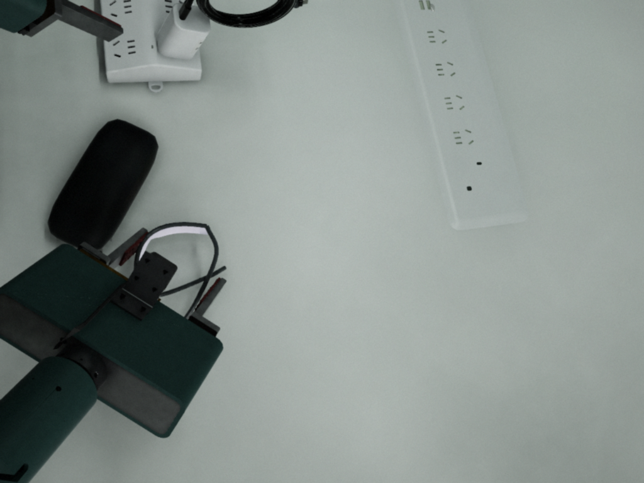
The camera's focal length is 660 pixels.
the white charger at (193, 24) camera range ... 61.8 cm.
range to the surface at (181, 263) ... 62.8 cm.
the black case at (109, 194) depth (from camera) ... 59.8 cm.
the black case at (109, 194) ↔ the white charger at (193, 24) distance ... 17.7 cm.
camera range to the safety glasses at (194, 229) ... 60.7 cm.
